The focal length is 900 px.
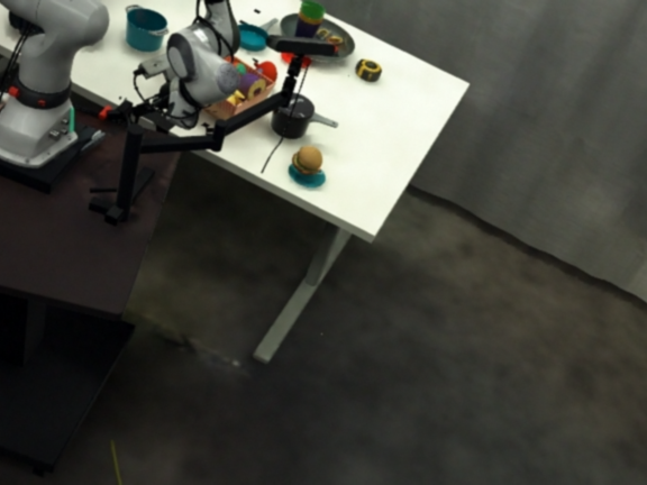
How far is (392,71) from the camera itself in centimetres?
289.9

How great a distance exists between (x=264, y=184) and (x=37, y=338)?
78.4 cm

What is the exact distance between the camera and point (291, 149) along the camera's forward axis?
2.47 metres

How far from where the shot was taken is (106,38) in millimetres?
2595

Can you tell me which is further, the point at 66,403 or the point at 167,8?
the point at 167,8

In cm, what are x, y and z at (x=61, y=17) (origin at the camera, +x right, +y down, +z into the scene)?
(-54.5, -46.8, 189.6)

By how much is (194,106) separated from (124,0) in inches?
33.93

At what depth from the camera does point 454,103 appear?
2864mm

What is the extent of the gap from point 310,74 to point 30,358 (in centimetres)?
115.8

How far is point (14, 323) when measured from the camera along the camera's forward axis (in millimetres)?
2386

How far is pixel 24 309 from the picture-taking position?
7.664ft

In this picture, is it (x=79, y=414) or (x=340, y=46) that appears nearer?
(x=79, y=414)

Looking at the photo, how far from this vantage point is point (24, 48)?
1997 mm

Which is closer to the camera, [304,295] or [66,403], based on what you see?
[66,403]

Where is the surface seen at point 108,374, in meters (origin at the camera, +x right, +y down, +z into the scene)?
(-0.609, 0.374, 2.581)

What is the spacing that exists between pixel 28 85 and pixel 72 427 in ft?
3.02

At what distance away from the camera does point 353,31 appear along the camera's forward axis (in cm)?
300.4
